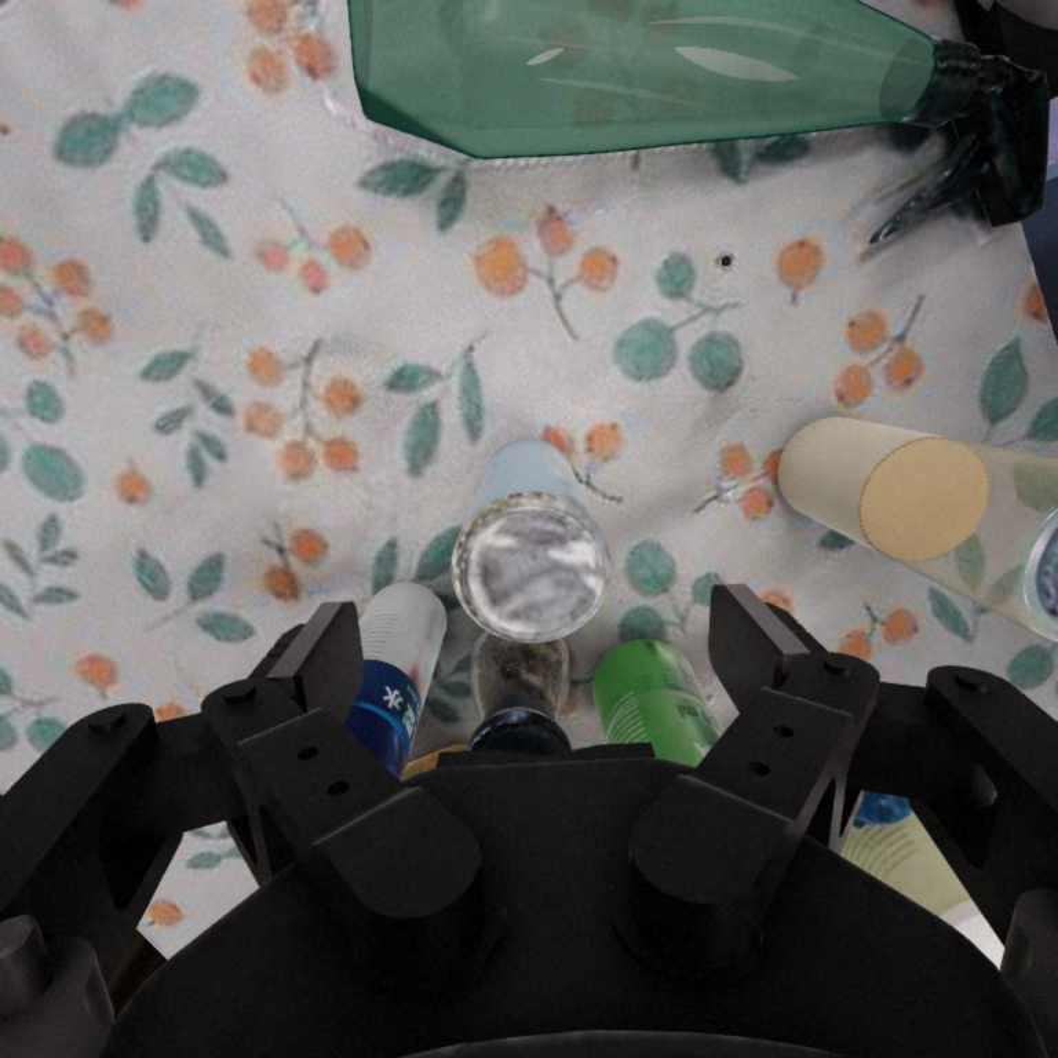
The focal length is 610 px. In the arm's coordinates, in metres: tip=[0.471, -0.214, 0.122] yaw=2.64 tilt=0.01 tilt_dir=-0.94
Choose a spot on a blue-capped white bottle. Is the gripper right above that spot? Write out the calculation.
Blue-capped white bottle: pixel (391, 649)
Where the gripper would land: (532, 549)
Offset right in the picture: about -0.067 m
Offset up in the picture: about -0.067 m
Picture right, in the arm's axes = (cos(yaw), sin(yaw)) = (cos(2.64), sin(2.64)) = (-0.877, 0.481)
Picture up, in the arm's axes = (-sin(yaw), cos(yaw)) = (-0.481, -0.877)
Move = offset right * picture right + offset up * picture up = -0.067 * (-0.877, 0.481) + (-0.067) * (-0.481, -0.877) = (0.091, 0.027) m
Goal = tip + move = (0.471, -0.214) + (0.091, 0.027) = (0.562, -0.187) m
Distance to move = sqrt(0.091^2 + 0.027^2) = 0.095 m
Lined up (within 0.02 m)? 0.095 >= 0.02, so no
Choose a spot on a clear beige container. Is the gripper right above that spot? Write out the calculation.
Clear beige container: pixel (871, 480)
Where the gripper would land: (532, 549)
Offset right in the picture: about 0.145 m
Offset up in the picture: about 0.006 m
Picture right, in the arm's axes = (cos(yaw), sin(yaw)) = (cos(2.64), sin(2.64)) = (-0.877, 0.481)
Picture up, in the arm's axes = (-sin(yaw), cos(yaw)) = (-0.481, -0.877)
Move = offset right * picture right + offset up * picture up = 0.145 * (-0.877, 0.481) + 0.006 * (-0.481, -0.877) = (-0.130, 0.064) m
Goal = tip + move = (0.471, -0.214) + (-0.130, 0.064) = (0.341, -0.150) m
Distance to move = sqrt((-0.130)^2 + 0.064^2) = 0.145 m
Lined up (within 0.02 m)? 0.145 >= 0.02, so no
